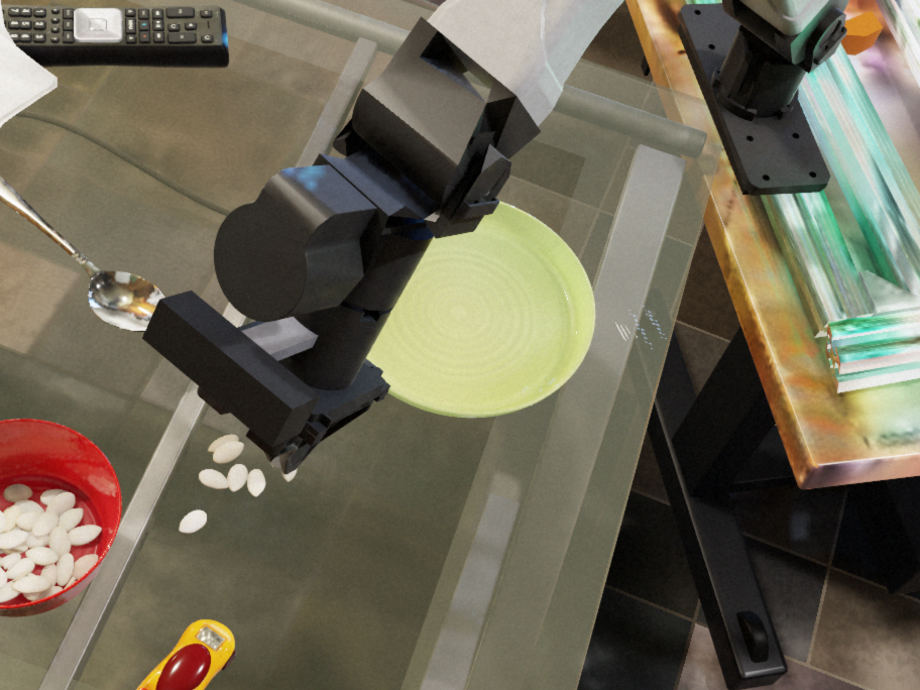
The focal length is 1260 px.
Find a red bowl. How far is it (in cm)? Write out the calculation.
Location: (1, 453)
Endpoints: (31, 418), (31, 615)
Size in the image = 615 − 418 = 197 px
Real size ≈ 11.8 cm
Distance = focal length × real size / size in the image = 1260 × 11.8 / 197 = 75.5 cm
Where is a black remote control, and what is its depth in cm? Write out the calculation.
Location: (167, 30)
Endpoints: (10, 35), (226, 36)
Size in the image = √((226 − 10)² + (36 − 35)²) = 216 px
Real size ≈ 15.6 cm
Distance = focal length × real size / size in the image = 1260 × 15.6 / 216 = 91.0 cm
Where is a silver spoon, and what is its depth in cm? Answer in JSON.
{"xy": [116, 297], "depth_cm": 85.3}
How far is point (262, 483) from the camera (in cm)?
79.5
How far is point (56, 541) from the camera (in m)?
0.75
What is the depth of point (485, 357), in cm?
86.8
